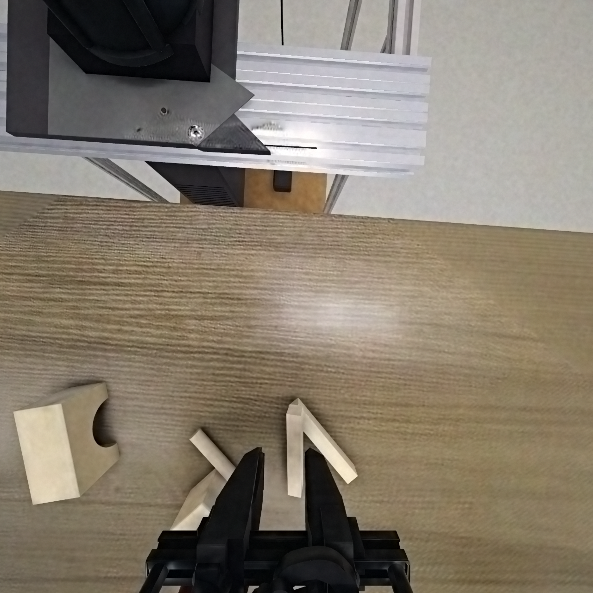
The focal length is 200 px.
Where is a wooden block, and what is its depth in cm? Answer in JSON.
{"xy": [48, 445], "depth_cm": 12.3}
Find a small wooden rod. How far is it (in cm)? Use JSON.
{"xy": [219, 463], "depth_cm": 14.7}
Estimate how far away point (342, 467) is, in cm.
14.6
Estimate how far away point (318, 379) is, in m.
0.15
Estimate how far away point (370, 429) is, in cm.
15.6
